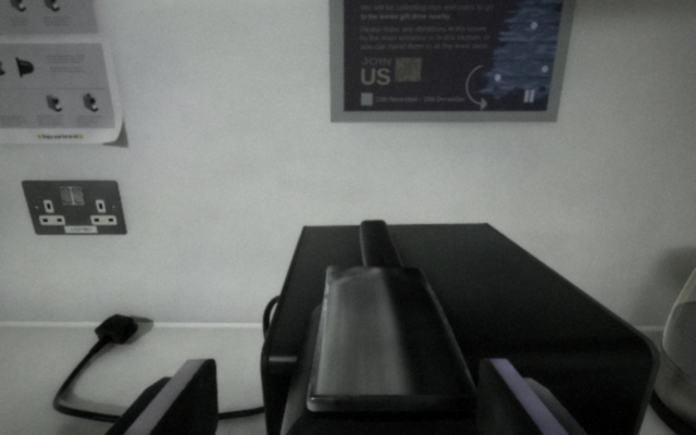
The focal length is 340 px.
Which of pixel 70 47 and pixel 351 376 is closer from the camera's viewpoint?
pixel 351 376

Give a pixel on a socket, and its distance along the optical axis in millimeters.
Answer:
[49,214], 524 millimeters

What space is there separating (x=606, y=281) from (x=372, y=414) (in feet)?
1.966

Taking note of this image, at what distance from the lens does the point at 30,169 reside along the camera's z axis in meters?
0.507

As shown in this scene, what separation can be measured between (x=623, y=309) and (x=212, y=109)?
0.714 m

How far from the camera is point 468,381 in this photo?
106mm

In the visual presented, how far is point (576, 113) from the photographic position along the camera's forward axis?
475mm

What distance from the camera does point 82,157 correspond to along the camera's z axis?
501mm

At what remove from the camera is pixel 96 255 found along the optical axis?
544mm

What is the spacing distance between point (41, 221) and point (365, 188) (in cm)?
50.4

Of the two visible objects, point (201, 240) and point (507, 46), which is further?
point (201, 240)

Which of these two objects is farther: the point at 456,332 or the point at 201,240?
the point at 201,240

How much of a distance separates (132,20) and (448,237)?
1.612 feet

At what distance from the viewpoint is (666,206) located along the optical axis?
0.509 meters

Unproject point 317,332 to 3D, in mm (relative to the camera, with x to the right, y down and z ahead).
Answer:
(-13, 49, 146)

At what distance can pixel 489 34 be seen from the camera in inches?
17.61

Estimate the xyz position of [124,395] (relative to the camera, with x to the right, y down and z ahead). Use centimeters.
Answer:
(-28.2, 22.4, 43.0)

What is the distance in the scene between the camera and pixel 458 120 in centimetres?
47.7
